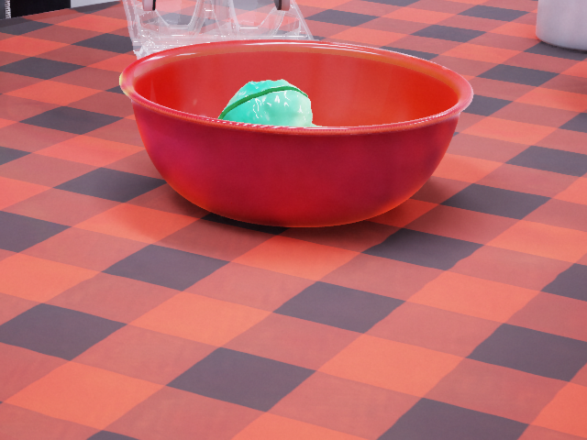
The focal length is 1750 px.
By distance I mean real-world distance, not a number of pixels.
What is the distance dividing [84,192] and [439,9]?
49.4 cm

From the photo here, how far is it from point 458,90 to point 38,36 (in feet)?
1.294

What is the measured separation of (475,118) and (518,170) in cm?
9.9

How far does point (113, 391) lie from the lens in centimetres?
60.7

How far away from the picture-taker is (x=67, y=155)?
0.873m

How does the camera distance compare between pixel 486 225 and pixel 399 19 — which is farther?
pixel 399 19

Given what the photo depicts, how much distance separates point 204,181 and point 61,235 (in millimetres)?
66

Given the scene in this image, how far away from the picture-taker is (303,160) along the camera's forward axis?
740 mm

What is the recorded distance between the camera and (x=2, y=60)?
3.455 feet

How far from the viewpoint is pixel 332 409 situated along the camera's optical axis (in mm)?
601

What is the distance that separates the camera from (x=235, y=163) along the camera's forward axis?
746 mm

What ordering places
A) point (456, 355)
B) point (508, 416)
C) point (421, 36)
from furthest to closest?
point (421, 36), point (456, 355), point (508, 416)

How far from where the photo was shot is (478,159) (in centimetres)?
89.5

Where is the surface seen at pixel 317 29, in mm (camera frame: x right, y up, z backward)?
(16, 127, -1171)

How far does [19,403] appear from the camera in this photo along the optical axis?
59.5 centimetres

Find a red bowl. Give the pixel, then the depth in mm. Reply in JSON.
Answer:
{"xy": [288, 184], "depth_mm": 747}

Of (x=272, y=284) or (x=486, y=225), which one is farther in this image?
(x=486, y=225)

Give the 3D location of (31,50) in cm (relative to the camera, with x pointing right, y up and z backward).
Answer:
(-16.1, 10.4, -108.0)
